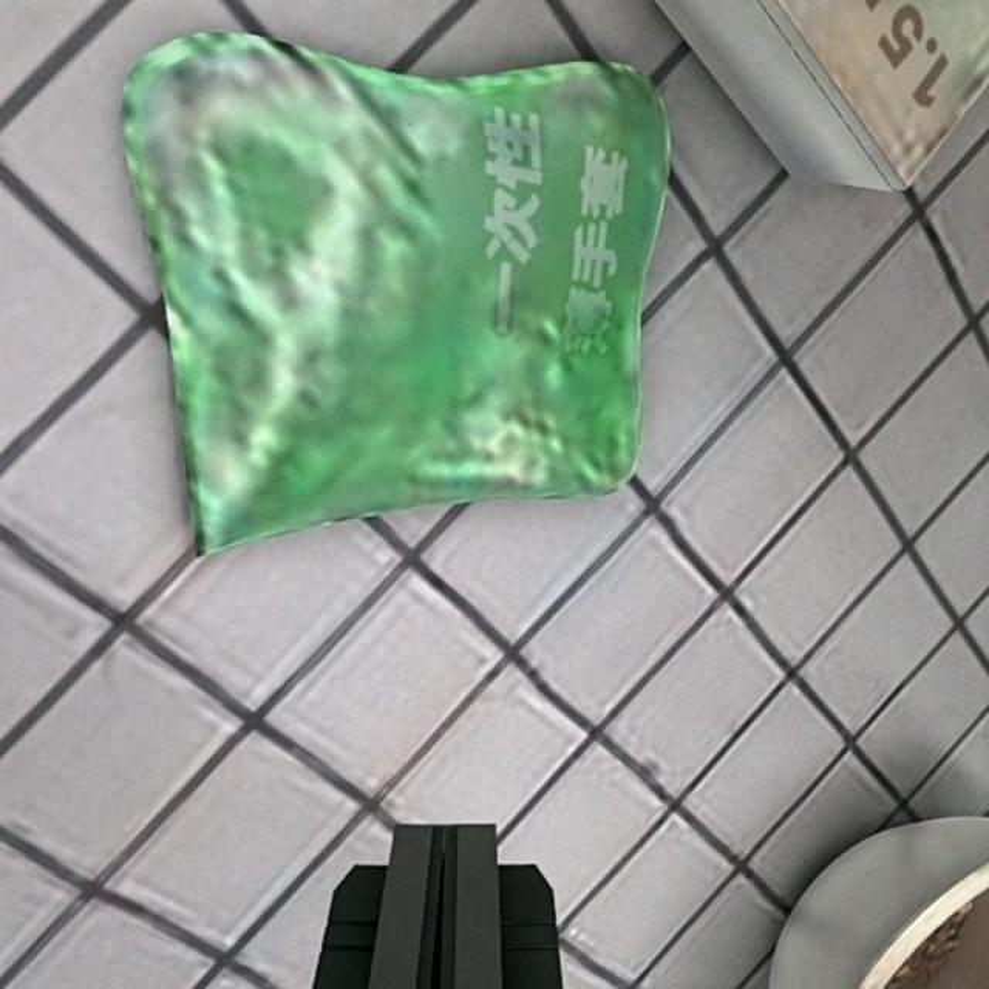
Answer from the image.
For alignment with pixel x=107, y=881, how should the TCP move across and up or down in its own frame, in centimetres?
left 7.4, then down 5.6
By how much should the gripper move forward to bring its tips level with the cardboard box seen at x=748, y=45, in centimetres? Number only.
11.1
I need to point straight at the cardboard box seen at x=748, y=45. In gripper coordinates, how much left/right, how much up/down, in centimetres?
right 5.4, then up 10.7
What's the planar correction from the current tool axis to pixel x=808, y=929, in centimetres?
right 9.3, then down 11.8
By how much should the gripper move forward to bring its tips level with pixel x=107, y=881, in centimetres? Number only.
7.4
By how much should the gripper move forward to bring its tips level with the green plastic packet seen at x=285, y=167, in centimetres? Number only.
8.3
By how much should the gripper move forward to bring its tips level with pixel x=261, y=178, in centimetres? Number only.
8.2
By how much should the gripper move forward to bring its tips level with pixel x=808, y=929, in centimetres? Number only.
13.1
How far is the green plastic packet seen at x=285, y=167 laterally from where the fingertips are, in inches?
left 1.2
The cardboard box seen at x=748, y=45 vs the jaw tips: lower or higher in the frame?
higher
